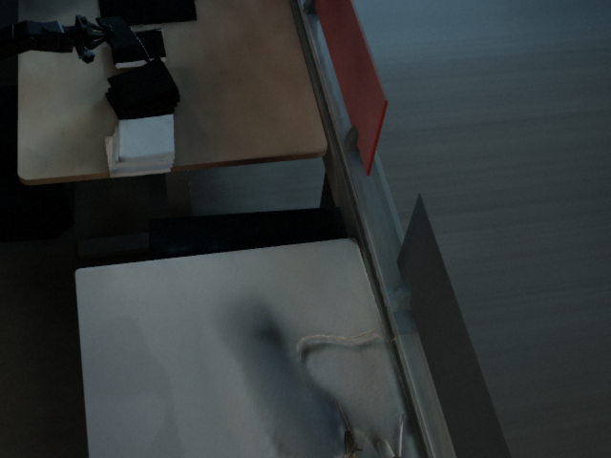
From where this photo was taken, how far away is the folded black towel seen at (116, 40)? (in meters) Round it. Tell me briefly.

It's about 2.3 metres away.

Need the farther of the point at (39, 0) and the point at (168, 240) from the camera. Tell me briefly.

The point at (39, 0) is more distant.

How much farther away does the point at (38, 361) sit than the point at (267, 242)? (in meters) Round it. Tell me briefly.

0.4 metres, approximately.

